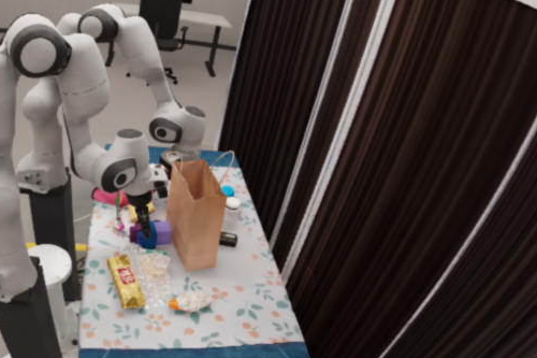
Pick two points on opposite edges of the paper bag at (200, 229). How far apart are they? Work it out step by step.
Real size ≈ 34.1 cm
Edge pixels: (200, 160), (200, 269)
Size in the image = 269 − 160 = 109 px
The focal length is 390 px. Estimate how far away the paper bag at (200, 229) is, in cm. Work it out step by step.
Distance from the camera = focal length × real size ÷ size in the image = 390 × 34.1 ÷ 109 = 122.0 cm
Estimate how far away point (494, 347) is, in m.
0.501
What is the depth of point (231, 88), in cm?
198.6
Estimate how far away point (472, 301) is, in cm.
67.4
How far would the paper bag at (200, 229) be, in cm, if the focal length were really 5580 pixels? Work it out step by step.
Distance from the camera = focal length × real size ÷ size in the image = 5580 × 34.1 ÷ 109 = 1745.7 cm
